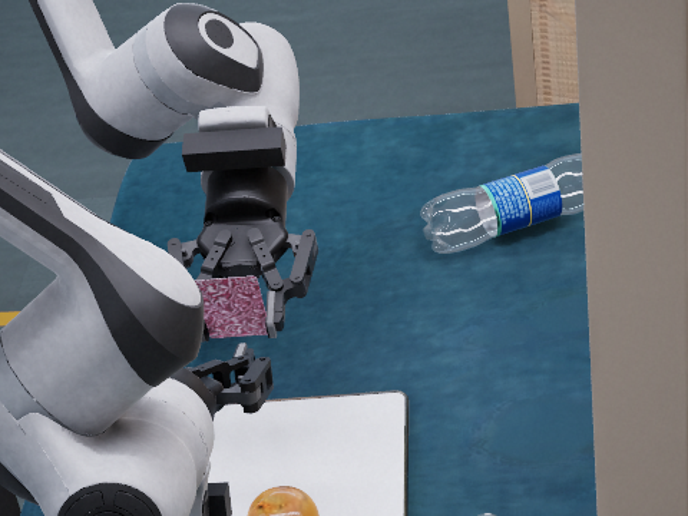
Point (225, 506) is at a depth of 1.4 m.
When the clear bottle at (465, 211) and point (5, 402) are compared by camera distance, the farther is the clear bottle at (465, 211).
Comparing point (291, 78) and point (642, 379), the smaller distance from the camera belongs to point (642, 379).
